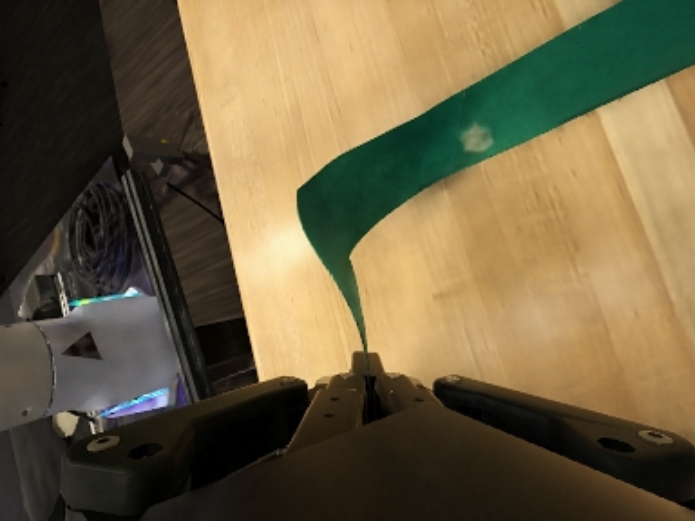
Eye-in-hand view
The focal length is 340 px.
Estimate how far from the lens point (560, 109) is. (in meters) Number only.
0.167
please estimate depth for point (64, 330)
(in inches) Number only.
15.5
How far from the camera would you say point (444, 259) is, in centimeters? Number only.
19.9
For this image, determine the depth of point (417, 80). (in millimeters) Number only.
207
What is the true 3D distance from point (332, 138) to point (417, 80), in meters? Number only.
0.067
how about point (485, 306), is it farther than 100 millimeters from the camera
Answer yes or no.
Yes.
